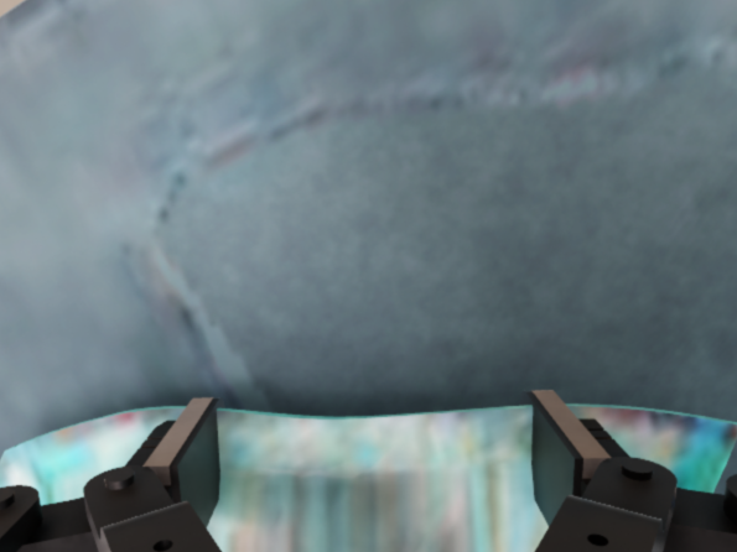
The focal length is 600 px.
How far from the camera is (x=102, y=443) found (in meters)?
0.140

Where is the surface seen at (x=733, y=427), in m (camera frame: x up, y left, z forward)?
(-0.034, -0.080, 0.135)

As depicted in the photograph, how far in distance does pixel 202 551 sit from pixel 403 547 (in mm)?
71

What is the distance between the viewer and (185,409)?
5.33 inches

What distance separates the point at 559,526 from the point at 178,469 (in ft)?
0.223

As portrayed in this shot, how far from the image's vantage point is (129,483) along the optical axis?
0.100 metres

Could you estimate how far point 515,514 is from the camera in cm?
13.5

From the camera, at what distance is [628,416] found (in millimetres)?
135

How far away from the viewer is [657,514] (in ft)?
0.296

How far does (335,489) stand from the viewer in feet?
0.456

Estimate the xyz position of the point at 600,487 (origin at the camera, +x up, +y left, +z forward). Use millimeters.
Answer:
(-35, -37, 98)

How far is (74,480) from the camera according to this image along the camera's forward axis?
0.141 meters

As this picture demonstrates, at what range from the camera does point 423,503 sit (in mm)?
136

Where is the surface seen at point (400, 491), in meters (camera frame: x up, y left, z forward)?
(-0.050, -0.007, 0.138)

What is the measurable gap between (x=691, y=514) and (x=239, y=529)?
0.092 meters

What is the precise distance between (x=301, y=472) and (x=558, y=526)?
0.074 metres
